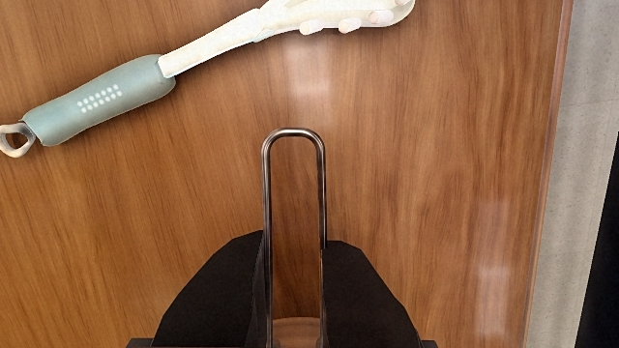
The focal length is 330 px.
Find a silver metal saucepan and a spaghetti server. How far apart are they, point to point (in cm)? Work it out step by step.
Silver metal saucepan: pixel (297, 331), depth ~ 11.6 cm
Spaghetti server: pixel (114, 90), depth ~ 11.6 cm
Gap in the image plane ~ 10.7 cm
Depth gap = 11.6 - 11.6 = 0.0 cm
Distance = sqrt(gap in the image plane**2 + depth gap**2) = sqrt(10.7**2 + 0.0**2) = 10.7 cm
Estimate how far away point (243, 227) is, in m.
0.147
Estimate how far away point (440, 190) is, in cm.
14.3
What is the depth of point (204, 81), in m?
0.126
